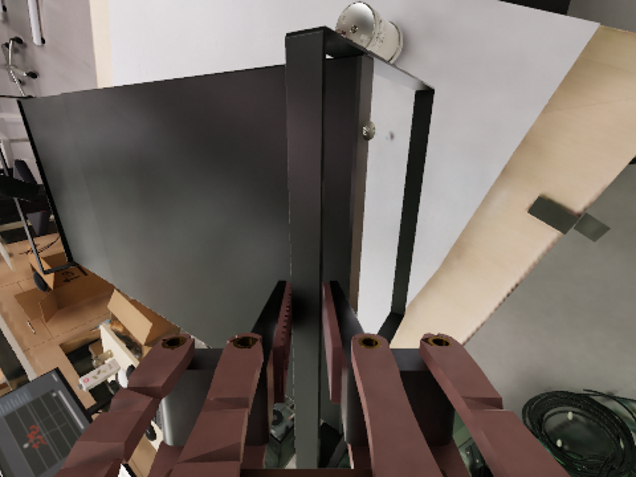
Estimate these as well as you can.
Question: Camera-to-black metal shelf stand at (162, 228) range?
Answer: Roughly 241 mm.

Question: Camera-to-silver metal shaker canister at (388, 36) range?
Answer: Roughly 299 mm.

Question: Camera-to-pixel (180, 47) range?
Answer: Roughly 516 mm.

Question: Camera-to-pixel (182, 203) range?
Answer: Roughly 214 mm.

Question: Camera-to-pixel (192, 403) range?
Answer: Roughly 74 mm.

